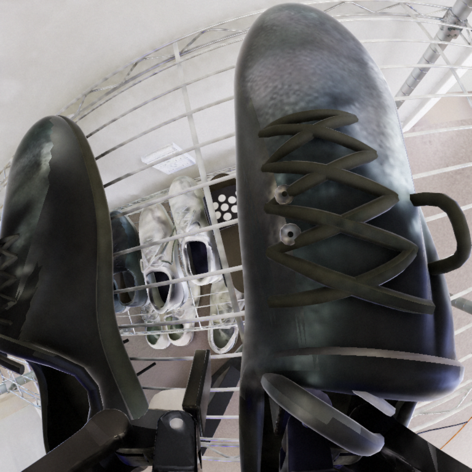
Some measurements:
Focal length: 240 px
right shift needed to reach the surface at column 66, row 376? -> no
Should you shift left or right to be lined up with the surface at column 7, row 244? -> From what I can see, left.
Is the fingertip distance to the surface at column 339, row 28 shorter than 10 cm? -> no
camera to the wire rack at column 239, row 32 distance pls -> Somewhere near 17.6 cm.
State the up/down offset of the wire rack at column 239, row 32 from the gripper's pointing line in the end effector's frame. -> Just 23.7 cm up.
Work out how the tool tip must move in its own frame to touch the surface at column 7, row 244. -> Move the gripper 15.1 cm left, 5.1 cm up and 1.5 cm forward.
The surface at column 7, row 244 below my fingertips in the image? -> No.
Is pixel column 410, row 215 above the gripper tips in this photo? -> Yes.
